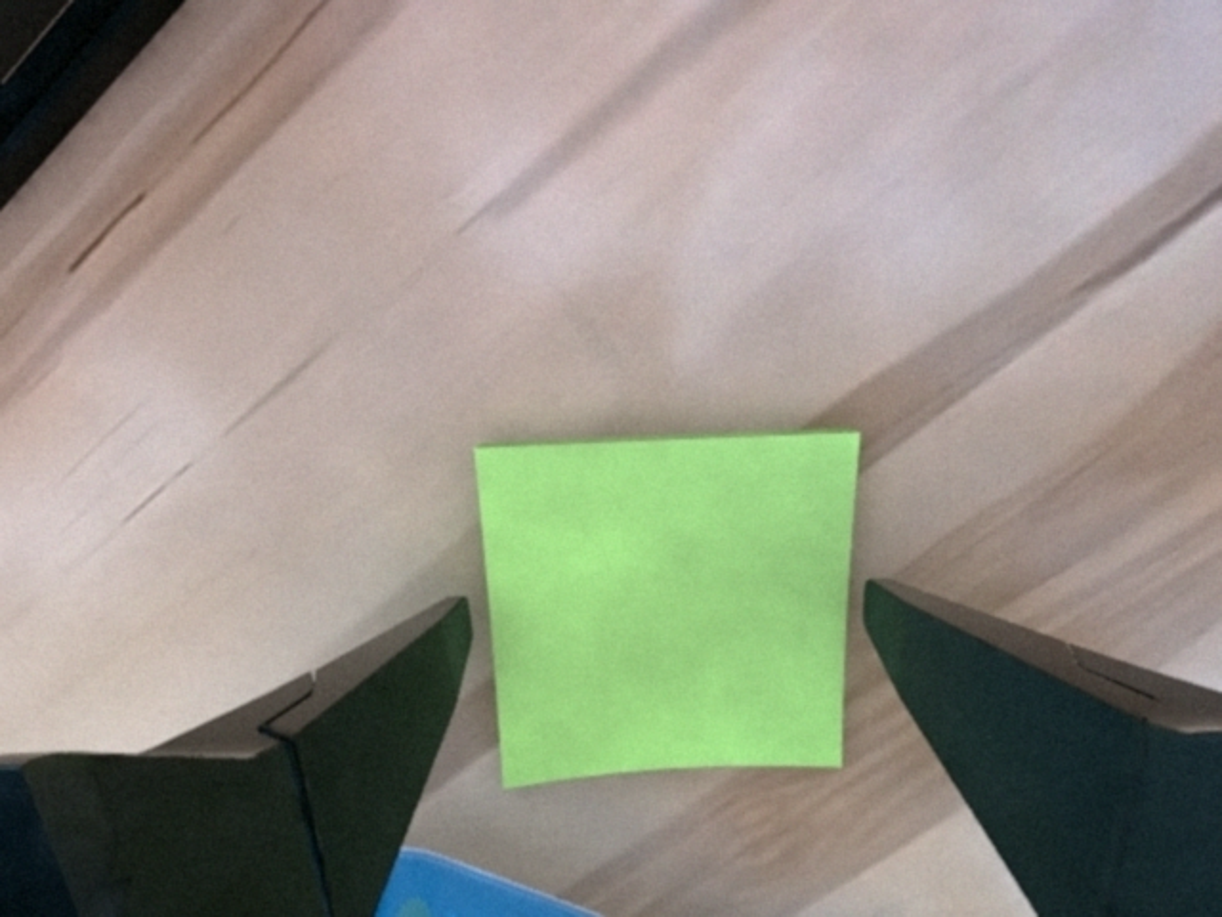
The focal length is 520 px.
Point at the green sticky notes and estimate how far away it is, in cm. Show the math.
Location: (732, 533)
Opposite edges: (491, 616), (847, 593)
Apparent span = sqrt((847 - 491)**2 + (616 - 593)**2) = 357 px
Real span ~ 7.5 cm
Distance = focal length * real span / apparent span = 520 * 7.5 / 357 = 10.9 cm
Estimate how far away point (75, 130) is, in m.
0.09
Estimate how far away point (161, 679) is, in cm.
11.7
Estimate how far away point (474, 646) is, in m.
0.12
